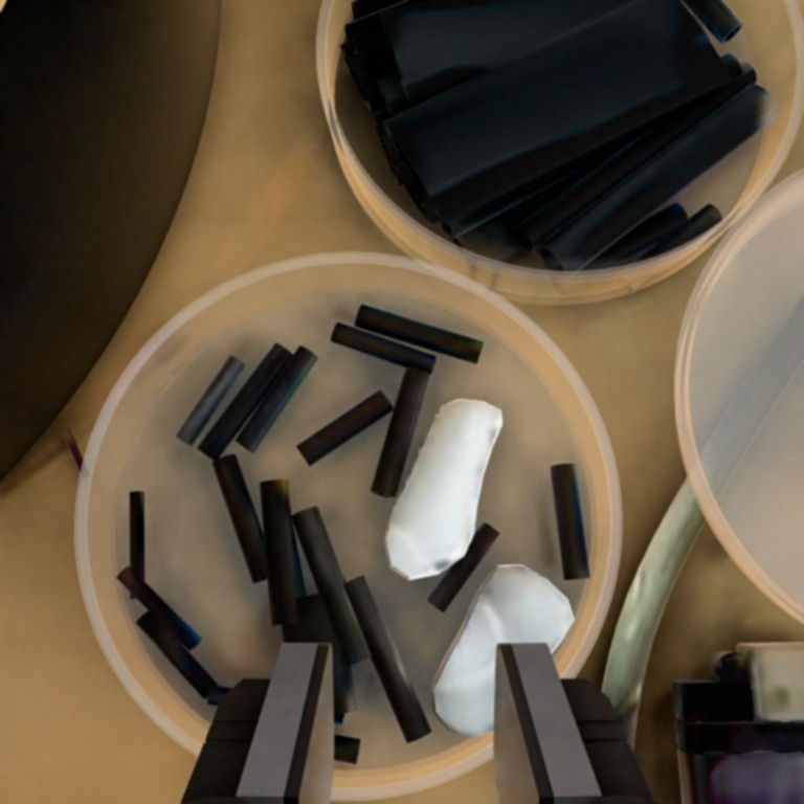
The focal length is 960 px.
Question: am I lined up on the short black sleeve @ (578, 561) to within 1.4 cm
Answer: no

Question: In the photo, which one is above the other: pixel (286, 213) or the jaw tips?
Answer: pixel (286, 213)

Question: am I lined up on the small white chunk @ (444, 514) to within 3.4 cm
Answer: yes

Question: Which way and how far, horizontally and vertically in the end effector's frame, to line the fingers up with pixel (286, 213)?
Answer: left 2.5 cm; up 6.7 cm

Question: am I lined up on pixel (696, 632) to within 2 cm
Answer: no

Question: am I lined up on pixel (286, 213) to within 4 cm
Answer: no

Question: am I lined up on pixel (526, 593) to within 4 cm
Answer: yes

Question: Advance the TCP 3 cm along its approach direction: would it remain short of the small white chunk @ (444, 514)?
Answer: yes

